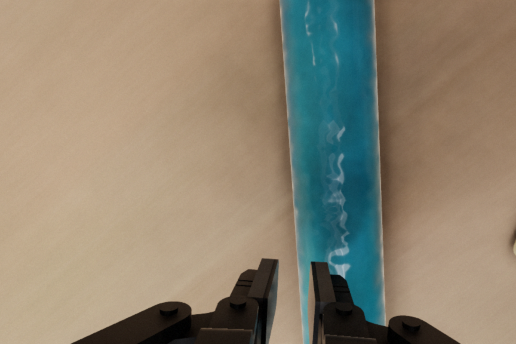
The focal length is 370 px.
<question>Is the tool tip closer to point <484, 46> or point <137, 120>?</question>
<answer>point <137, 120></answer>
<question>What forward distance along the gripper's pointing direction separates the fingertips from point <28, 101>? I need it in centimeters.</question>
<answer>7.1</answer>
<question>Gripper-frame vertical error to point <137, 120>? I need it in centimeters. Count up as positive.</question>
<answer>6.6</answer>
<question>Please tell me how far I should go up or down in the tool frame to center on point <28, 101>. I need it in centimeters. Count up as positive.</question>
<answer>7.7</answer>
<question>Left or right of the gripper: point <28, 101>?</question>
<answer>left</answer>
